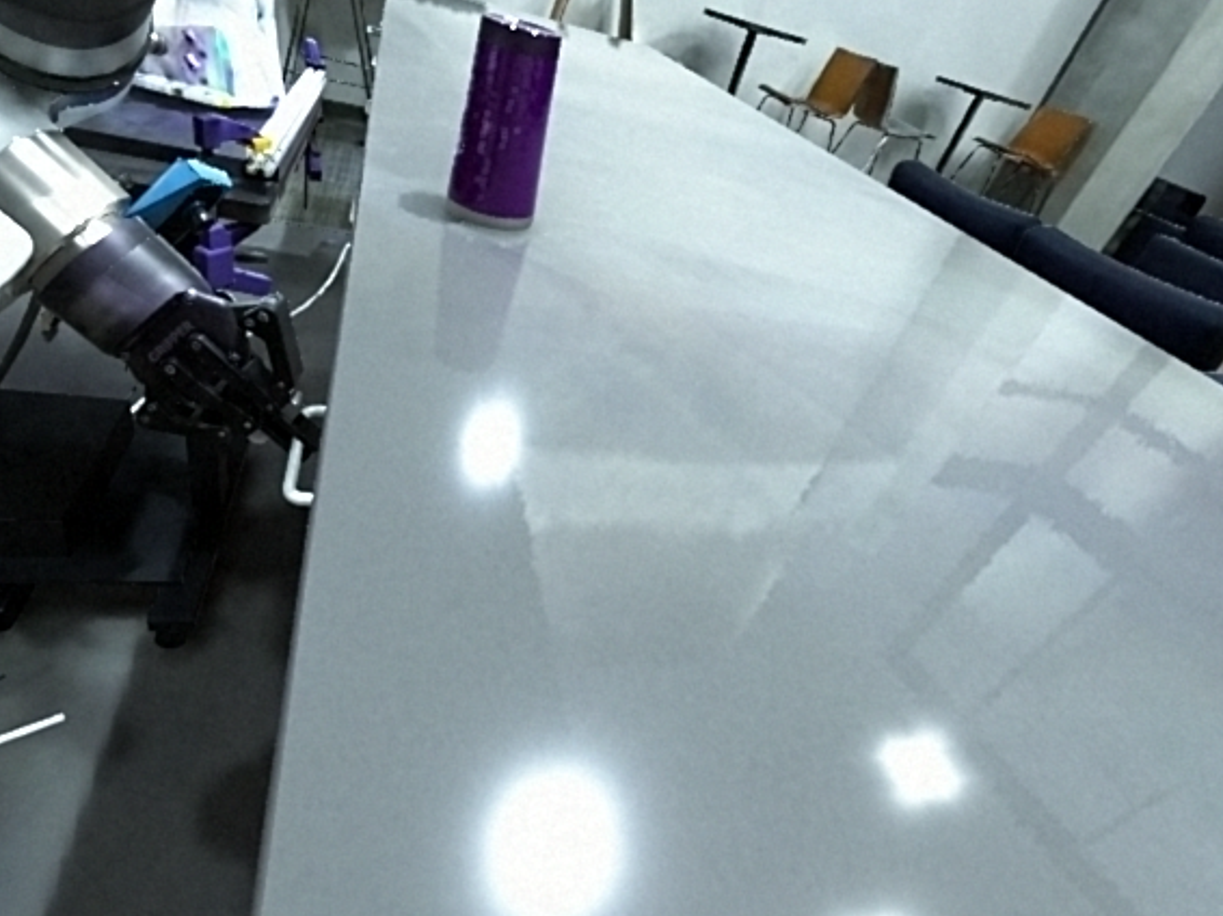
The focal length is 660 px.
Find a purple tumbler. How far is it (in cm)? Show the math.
Position in the image: (493, 154)
Opposite edges: (462, 115), (546, 131)
Size in the image = √((546 − 462)² + (131 − 115)²) = 86 px
Physical size ≈ 7.2 cm
Distance = focal length × physical size ÷ size in the image = 660 × 7.2 ÷ 86 = 55.3 cm
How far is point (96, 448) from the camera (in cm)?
122.2
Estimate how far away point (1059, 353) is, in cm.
71.7
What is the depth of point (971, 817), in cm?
24.3
